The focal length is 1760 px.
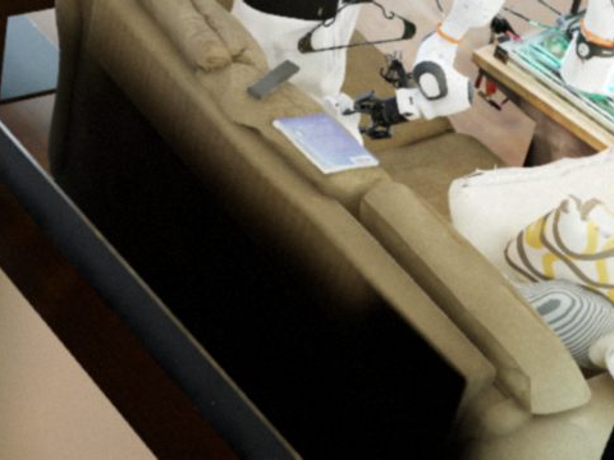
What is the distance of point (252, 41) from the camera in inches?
173.71

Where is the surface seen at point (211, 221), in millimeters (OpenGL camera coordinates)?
(-238, 21, -4401)

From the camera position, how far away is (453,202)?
4076 millimetres

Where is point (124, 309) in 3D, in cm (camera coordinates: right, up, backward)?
(-49.1, -21.5, -474.3)

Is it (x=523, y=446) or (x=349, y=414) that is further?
(x=349, y=414)

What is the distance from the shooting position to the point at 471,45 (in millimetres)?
6331

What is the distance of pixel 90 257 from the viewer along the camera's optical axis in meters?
4.828

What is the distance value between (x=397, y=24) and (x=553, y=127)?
5.637 ft

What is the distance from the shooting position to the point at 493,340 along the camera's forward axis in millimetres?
3659

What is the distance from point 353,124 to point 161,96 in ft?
1.821

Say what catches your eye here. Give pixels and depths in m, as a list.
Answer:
- purple book [312, 133]: 4.132 m
- couch [297, 102]: 4.251 m
- black remote control [255, 90]: 4.219 m
- black hanger [411, 31]: 4.828 m

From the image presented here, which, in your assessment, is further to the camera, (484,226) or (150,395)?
(150,395)

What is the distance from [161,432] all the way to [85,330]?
16.45 inches

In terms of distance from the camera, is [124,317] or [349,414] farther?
[124,317]

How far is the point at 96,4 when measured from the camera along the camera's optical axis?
4572 millimetres

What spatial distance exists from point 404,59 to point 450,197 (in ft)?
7.053

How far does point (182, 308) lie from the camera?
182.07 inches

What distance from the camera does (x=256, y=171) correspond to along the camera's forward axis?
160.71 inches
